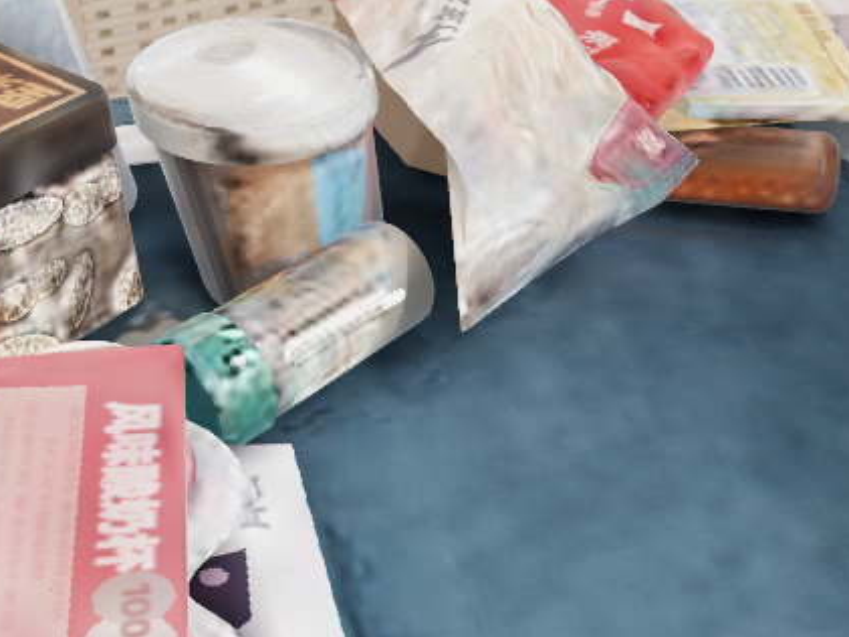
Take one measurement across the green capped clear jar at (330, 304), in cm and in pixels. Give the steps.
Actual size: about 3.7 cm
Opposite edges: (302, 258), (364, 358)
Apparent size = sqrt((364 - 302)^2 + (358 - 258)^2) = 118 px
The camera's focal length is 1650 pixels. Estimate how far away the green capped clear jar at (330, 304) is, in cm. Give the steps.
Distance from the camera = focal length * actual size / apparent size = 1650 * 3.7 / 118 = 51.7 cm
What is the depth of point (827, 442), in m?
0.51
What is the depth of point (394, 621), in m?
0.44
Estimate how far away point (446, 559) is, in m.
0.46
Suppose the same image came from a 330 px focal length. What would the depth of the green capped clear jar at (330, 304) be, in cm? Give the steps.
Distance from the camera = focal length * actual size / apparent size = 330 * 3.7 / 118 = 10.3 cm
